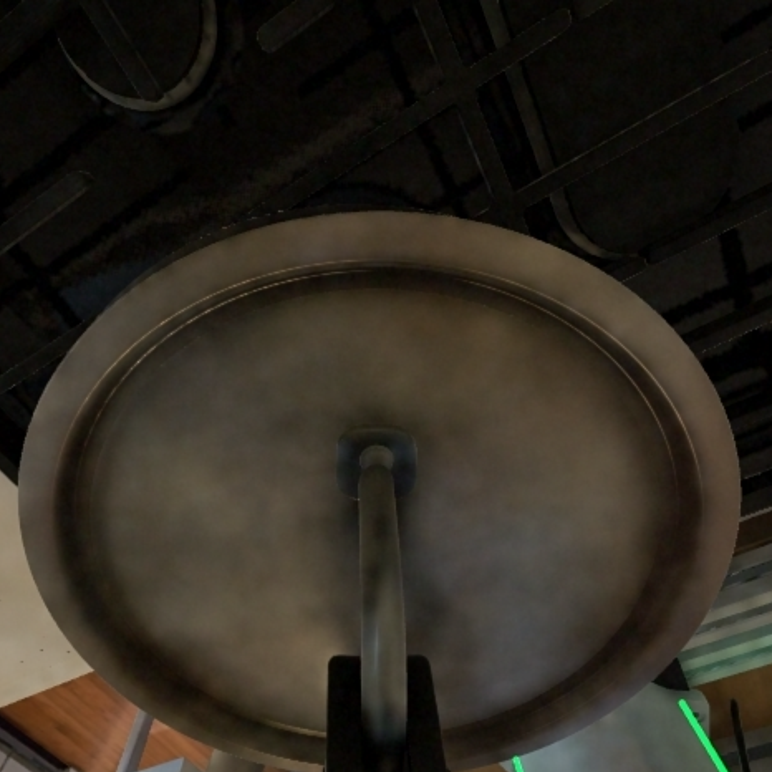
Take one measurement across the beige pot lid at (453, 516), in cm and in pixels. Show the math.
True span ≈ 18.2 cm
Opposite edges: (39, 397), (718, 593)
Span in pixels = √((718 − 39)² + (593 − 397)²) = 707 px
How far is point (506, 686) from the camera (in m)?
0.149
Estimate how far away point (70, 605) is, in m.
0.137
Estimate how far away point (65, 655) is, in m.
0.383
